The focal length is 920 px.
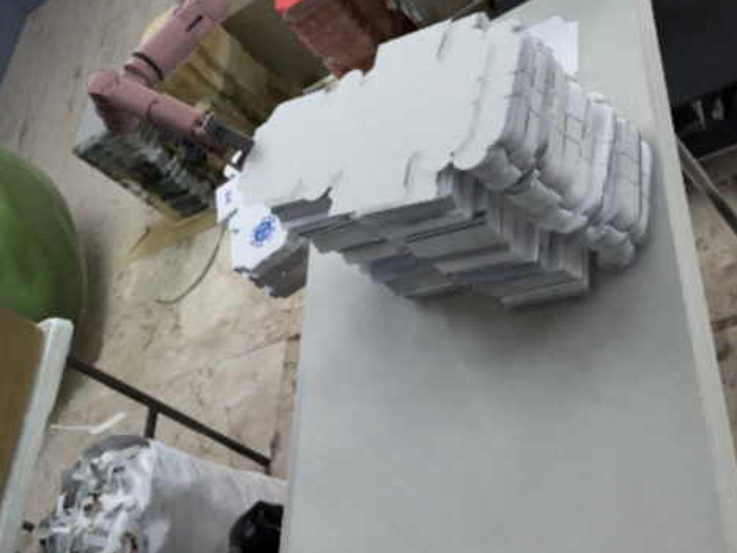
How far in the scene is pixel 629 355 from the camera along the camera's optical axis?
107.6 cm

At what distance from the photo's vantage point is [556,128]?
1045mm

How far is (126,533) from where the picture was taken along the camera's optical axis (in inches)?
66.19

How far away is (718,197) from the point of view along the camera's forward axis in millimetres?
1769

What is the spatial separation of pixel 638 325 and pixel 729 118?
1.032 metres

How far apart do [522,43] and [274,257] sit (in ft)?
3.300

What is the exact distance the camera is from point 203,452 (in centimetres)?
268.8

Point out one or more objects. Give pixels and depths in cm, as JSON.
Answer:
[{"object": "white cardboard blank", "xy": [329, 137], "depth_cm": 117.0}]

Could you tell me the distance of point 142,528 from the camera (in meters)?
1.632

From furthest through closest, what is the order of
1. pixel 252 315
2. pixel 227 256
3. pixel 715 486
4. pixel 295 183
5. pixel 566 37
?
pixel 227 256 → pixel 252 315 → pixel 566 37 → pixel 295 183 → pixel 715 486

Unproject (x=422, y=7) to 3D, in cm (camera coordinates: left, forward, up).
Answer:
(-13.9, 236.9, 69.1)

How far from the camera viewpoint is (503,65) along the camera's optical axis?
1019 millimetres

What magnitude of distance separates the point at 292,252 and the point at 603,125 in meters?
0.948

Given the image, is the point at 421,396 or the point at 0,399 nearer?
the point at 421,396

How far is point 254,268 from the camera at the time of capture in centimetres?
194.6

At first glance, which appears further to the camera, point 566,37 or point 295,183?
point 566,37

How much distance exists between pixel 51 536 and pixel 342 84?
1212 mm

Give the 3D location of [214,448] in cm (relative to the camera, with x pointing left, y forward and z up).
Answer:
(44.6, 266.6, -49.9)
